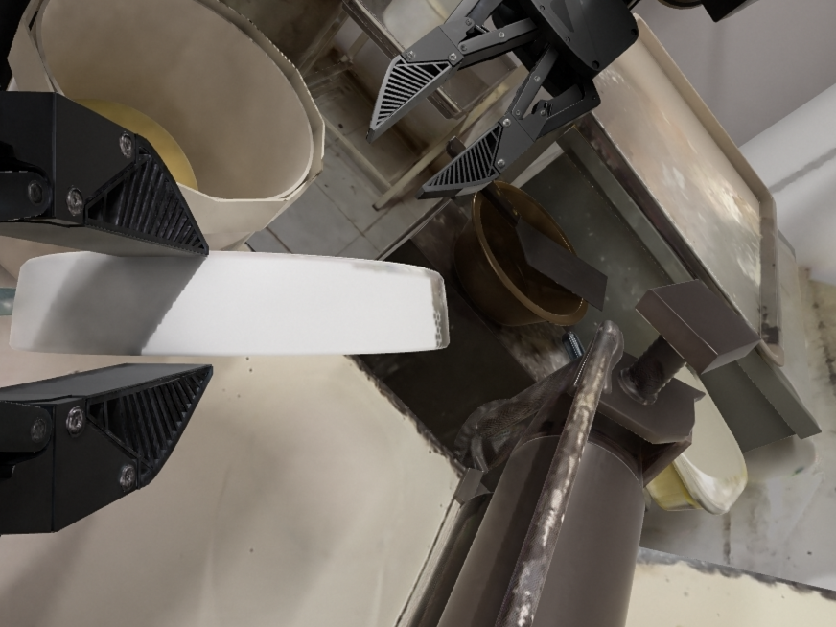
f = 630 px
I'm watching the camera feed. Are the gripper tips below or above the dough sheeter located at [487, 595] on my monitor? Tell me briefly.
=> In the picture, the gripper tips are above the dough sheeter located at [487, 595].
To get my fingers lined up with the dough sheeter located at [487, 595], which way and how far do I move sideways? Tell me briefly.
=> From here, 4.0 inches to the right.
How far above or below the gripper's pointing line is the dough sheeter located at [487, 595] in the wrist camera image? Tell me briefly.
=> Just 5.5 inches down.
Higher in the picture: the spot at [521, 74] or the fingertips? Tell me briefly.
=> In the picture, the spot at [521, 74] appears higher than the fingertips.
